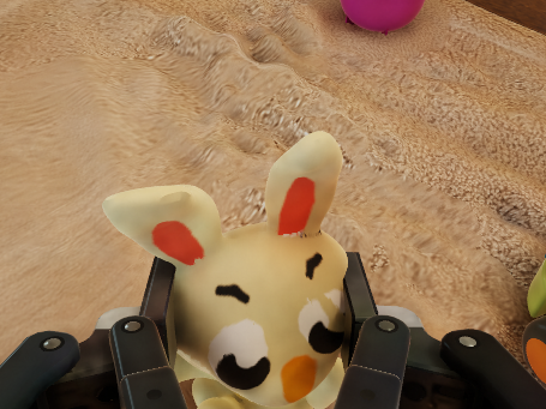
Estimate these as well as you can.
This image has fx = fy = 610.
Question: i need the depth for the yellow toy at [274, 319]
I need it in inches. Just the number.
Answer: 6.4

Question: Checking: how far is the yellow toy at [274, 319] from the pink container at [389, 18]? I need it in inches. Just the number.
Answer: 10.7

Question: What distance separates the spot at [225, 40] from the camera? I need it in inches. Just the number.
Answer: 14.6

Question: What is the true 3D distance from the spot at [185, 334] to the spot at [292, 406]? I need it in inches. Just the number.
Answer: 2.3

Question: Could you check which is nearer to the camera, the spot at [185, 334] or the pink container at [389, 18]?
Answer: spot at [185, 334]

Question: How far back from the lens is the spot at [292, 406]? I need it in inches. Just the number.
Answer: 8.2

